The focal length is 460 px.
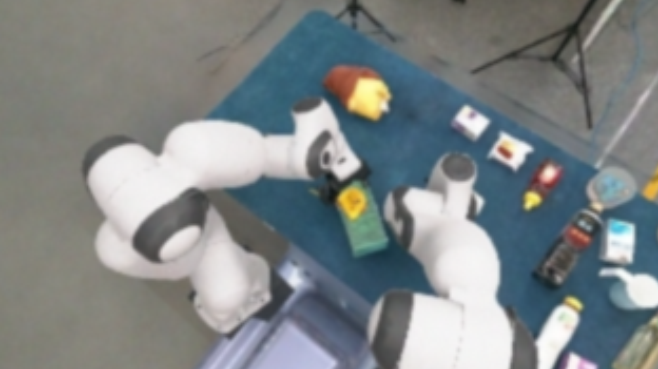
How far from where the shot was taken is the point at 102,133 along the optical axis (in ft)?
7.567

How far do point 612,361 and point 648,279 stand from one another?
223 mm

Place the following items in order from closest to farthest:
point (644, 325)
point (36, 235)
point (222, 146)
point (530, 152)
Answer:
point (222, 146)
point (644, 325)
point (530, 152)
point (36, 235)

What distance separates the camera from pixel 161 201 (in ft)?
2.041

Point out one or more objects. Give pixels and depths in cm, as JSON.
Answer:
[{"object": "white bottle", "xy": [547, 346], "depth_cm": 114.4}]

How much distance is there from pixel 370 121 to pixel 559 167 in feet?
1.830

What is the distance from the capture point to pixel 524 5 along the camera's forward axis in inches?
95.11

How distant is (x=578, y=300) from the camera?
1.229m

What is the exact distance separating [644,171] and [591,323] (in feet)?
3.957

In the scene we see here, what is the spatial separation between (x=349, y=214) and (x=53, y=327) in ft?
5.151

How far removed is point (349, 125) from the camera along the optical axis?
144.0cm

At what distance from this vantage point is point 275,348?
1.204m

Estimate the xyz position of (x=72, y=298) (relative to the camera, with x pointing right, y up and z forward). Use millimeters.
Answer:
(-1133, -499, 2035)

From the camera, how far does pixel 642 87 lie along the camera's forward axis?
2216 millimetres

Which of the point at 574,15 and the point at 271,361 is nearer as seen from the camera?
the point at 271,361

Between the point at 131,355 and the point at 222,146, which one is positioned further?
the point at 131,355

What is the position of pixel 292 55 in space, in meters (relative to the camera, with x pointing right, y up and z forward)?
(-0.125, 0.437, 1.540)

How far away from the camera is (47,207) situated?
7.179ft
